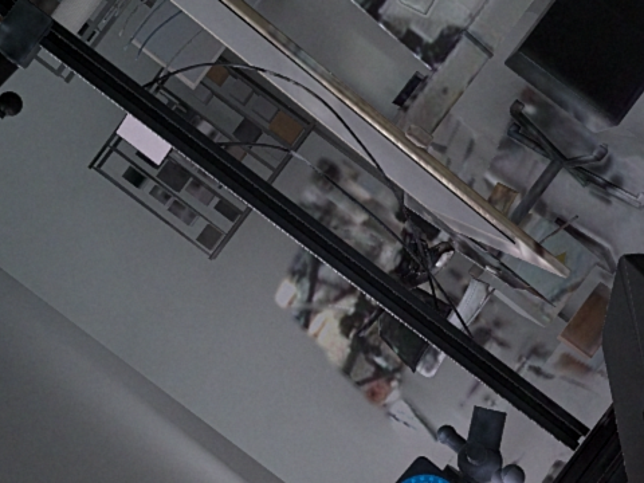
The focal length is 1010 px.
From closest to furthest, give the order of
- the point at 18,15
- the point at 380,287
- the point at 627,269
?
the point at 627,269 → the point at 18,15 → the point at 380,287

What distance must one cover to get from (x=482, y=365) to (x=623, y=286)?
137.5 centimetres

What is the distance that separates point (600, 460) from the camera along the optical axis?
1.452 metres

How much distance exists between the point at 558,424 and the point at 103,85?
0.809 metres

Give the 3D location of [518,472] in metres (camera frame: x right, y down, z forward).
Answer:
(0.275, 0.324, 1.424)

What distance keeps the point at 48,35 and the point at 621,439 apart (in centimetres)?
136.8

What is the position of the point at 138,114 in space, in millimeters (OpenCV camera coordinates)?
(-252, -175, 1390)

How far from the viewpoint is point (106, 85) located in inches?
54.49

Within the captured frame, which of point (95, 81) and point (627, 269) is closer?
point (627, 269)

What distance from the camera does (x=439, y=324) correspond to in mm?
1444

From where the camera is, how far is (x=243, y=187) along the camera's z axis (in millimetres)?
1420

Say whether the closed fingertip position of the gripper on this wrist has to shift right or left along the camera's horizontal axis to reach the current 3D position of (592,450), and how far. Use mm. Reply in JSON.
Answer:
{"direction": "right", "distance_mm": 401}

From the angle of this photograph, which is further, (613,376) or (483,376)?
(483,376)

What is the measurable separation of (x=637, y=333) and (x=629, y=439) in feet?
0.042

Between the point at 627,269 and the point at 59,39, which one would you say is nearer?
the point at 627,269

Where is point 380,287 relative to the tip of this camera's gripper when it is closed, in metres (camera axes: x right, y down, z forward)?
(0.088, 0.058, 1.326)

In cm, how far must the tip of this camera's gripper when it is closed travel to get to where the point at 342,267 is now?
130.9

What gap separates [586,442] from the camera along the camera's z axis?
5.004 ft

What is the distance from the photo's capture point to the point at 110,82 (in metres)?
1.396

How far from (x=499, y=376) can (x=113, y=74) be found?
27.31 inches

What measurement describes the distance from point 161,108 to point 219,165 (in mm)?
112

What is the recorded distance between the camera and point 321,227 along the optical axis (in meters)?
1.421

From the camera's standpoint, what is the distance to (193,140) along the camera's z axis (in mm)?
1410

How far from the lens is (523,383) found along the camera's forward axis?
4.789 ft

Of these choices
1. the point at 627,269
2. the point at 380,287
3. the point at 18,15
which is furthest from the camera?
the point at 380,287

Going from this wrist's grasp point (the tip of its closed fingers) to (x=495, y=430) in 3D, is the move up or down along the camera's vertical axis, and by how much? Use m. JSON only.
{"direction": "down", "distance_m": 0.260}

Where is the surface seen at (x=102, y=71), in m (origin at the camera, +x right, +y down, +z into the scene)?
(-0.303, -0.235, 1.395)
